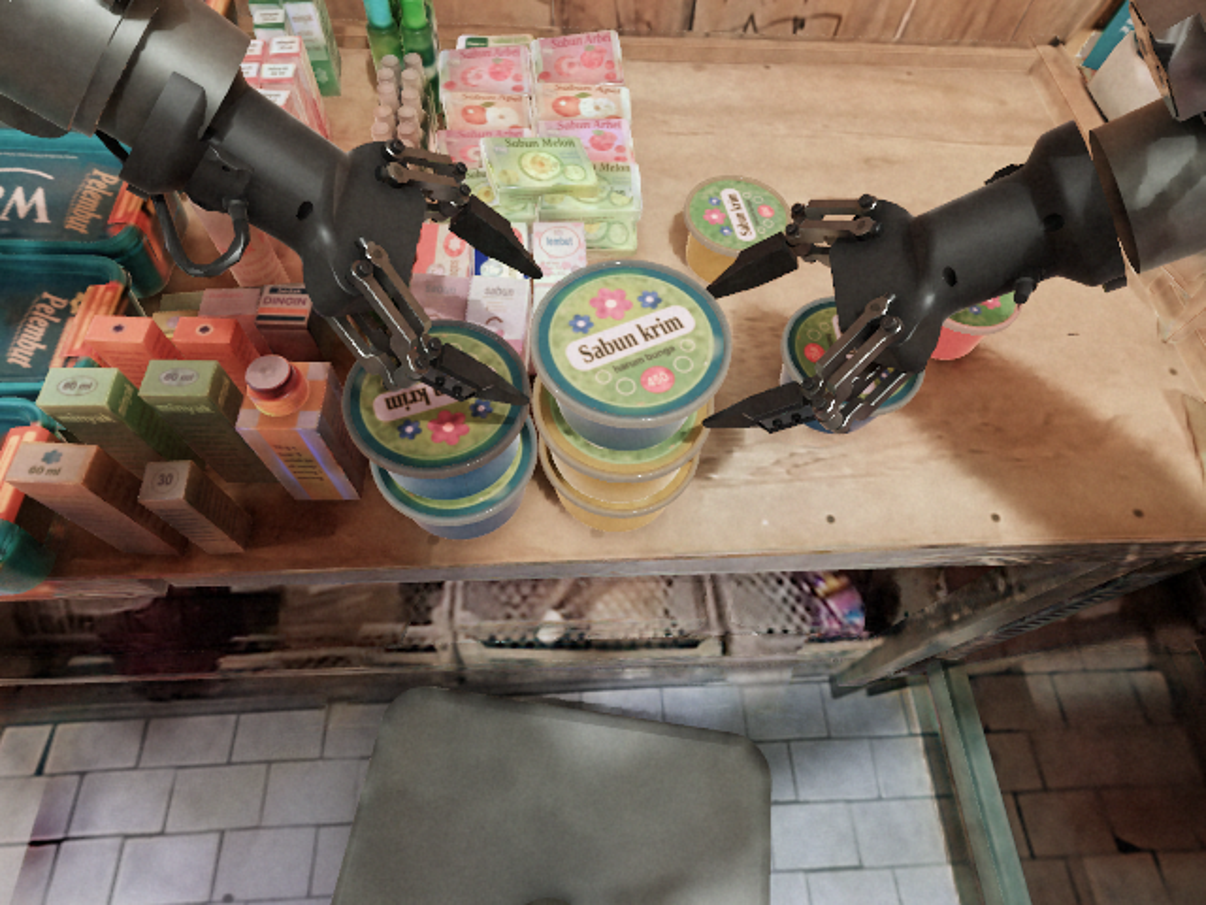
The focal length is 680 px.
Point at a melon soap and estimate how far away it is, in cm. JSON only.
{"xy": [519, 172], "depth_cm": 59.7}
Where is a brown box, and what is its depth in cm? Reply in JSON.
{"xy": [208, 510], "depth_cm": 44.1}
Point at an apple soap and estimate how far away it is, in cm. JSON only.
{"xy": [553, 106], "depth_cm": 66.9}
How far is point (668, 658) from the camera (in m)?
1.113
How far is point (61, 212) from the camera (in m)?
0.551
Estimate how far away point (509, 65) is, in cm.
70.3
